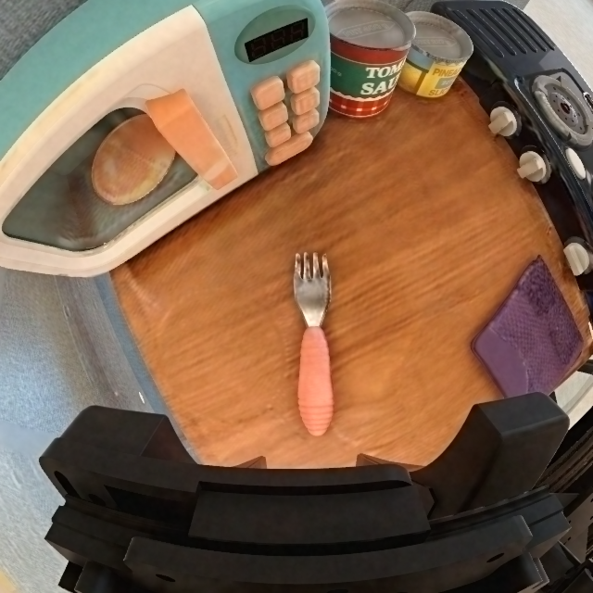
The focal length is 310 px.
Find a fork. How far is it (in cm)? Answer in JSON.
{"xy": [314, 373], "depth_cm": 20.3}
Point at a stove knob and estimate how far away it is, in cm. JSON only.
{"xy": [526, 170], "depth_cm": 20.2}
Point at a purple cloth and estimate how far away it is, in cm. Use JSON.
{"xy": [544, 332], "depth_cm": 19.9}
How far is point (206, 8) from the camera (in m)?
0.073
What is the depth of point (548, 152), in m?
0.179
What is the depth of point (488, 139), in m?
0.219
